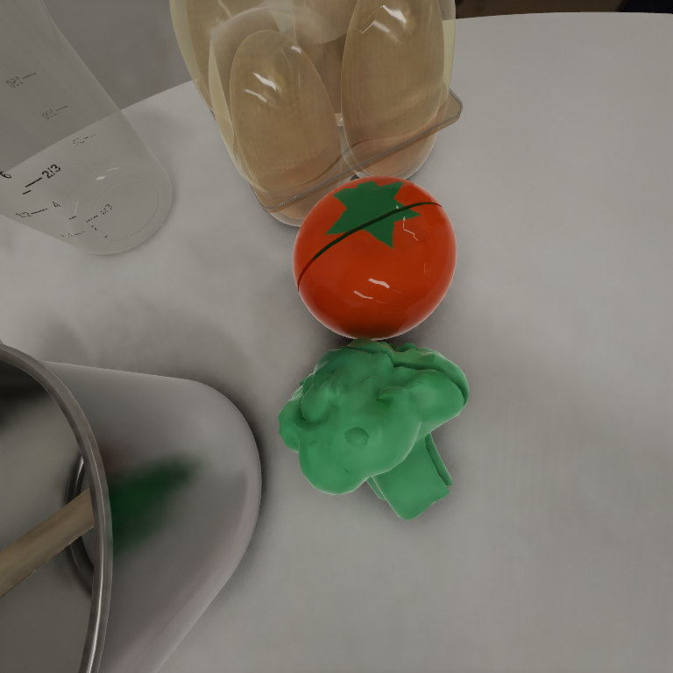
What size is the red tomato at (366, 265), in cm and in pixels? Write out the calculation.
Actual span ≈ 5.5 cm
Edge pixels: (315, 317), (434, 198)
Span in the image = sqrt((434 - 315)^2 + (317 - 198)^2) = 168 px
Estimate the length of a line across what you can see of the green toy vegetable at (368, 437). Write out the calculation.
Actual span ≈ 4.3 cm
Edge pixels: (350, 492), (400, 347)
Span in the image = sqrt((400 - 350)^2 + (492 - 347)^2) = 153 px
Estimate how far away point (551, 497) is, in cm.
9.0
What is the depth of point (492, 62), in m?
0.15
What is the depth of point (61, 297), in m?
0.14
